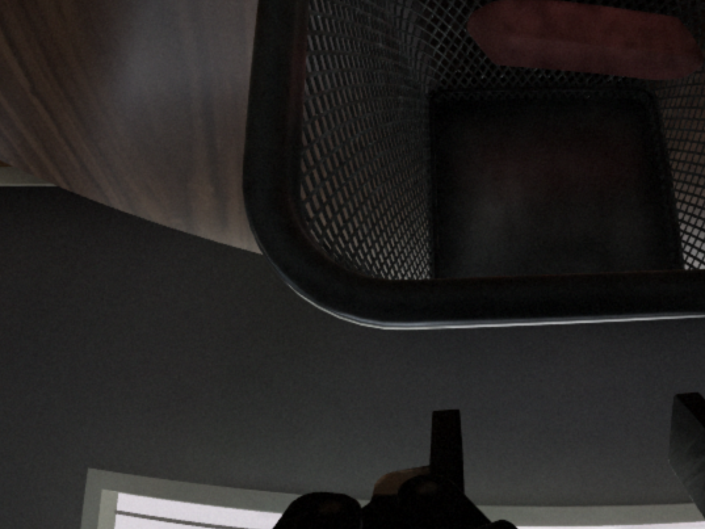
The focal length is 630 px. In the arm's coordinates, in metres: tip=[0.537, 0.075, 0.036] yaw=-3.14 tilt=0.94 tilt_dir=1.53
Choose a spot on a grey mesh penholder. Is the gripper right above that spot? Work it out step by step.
Grey mesh penholder: pixel (534, 204)
Going straight down, the gripper lands at: (545, 135)
Offset right in the picture ≈ -0.008 m
Offset up in the picture ≈ 0.018 m, after correcting for the viewing angle (in raw pixels, the point is below the landing spot)
Picture right, in the arm's axes = (cos(yaw), sin(yaw)) = (cos(-3.14), sin(-3.14)) = (-1.000, -0.002)
Picture up, in the arm's axes = (-sin(yaw), cos(yaw)) = (0.002, -1.000)
Move = offset right × picture right + offset up × picture up = -0.008 × (-1.000, -0.002) + 0.018 × (0.002, -1.000) = (0.008, -0.018) m
Target = tip + move = (0.537, 0.075) + (0.008, -0.018) = (0.545, 0.057) m
Length of the move = √(0.008² + (-0.018)²) = 0.01970 m
Lined up (within 0.02 m)? 0.01970 < 0.02, so yes
